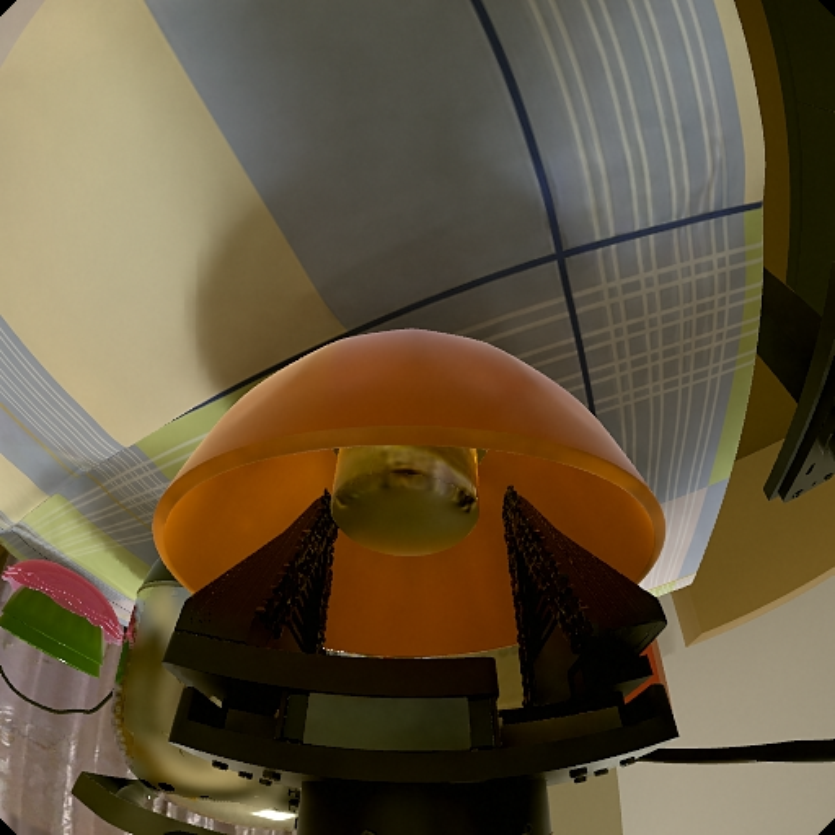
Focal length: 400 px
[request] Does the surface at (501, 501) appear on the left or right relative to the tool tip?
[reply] right
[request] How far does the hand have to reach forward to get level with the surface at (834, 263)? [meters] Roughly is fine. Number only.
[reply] 0.02
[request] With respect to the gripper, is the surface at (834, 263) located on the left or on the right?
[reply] right
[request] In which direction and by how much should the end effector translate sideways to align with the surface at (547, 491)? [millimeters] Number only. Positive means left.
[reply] -51
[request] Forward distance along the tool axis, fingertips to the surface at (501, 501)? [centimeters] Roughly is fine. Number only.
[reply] 2
